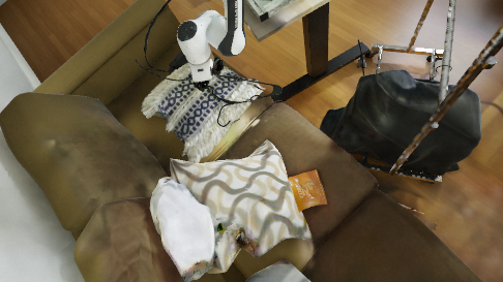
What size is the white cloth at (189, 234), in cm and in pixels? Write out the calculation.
Actual span ≈ 36.0 cm
Edges: (165, 177), (205, 272)
Span in pixels = √((205 - 165)² + (272 - 177)²) = 103 px
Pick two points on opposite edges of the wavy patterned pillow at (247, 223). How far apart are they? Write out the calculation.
Actual span ≈ 36.1 cm
Edges: (224, 160), (260, 257)
Span in pixels = √((260 - 224)² + (257 - 160)²) = 103 px
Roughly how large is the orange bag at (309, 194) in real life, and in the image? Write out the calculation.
Actual span ≈ 13.1 cm
Edges: (302, 173), (313, 206)
Span in pixels = √((313 - 302)² + (206 - 173)²) = 35 px
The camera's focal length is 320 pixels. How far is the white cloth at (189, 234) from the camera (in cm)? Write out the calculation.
Depth = focal length × actual span / span in pixels = 320 × 36.0 / 103 = 111.8 cm
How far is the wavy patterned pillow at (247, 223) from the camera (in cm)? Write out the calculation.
Depth = focal length × actual span / span in pixels = 320 × 36.1 / 103 = 112.2 cm
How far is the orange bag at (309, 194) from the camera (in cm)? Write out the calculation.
Depth = focal length × actual span / span in pixels = 320 × 13.1 / 35 = 119.8 cm
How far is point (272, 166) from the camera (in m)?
1.253
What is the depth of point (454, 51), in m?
1.822
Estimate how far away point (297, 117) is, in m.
1.436
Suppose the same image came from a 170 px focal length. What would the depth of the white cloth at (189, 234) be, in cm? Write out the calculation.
Depth = focal length × actual span / span in pixels = 170 × 36.0 / 103 = 59.4 cm
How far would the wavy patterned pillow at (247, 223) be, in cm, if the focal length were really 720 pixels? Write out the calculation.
Depth = focal length × actual span / span in pixels = 720 × 36.1 / 103 = 252.3 cm
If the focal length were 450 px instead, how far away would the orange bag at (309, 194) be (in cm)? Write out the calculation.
Depth = focal length × actual span / span in pixels = 450 × 13.1 / 35 = 168.4 cm
